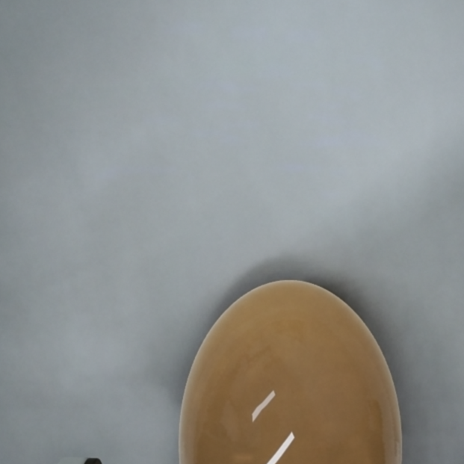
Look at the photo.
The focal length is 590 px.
Alignment to the surface at column 239, row 1, two components please: lateral and vertical. Left: 0.009 m; up: 0.089 m
I need to know whether the surface at column 353, row 77 is less than 0.2 m from the hand's fingertips. Answer yes or no. Yes
Camera view: the surface at column 403, row 266 left or right of the gripper? Right
how far forward must the claw go to be level with the surface at column 403, row 266 0.024 m
As the gripper's camera sees it, which way, up or down, to aim at the surface at column 403, row 266? Up
how far ahead of the gripper tips is the surface at column 239, row 1 along its axis 0.024 m
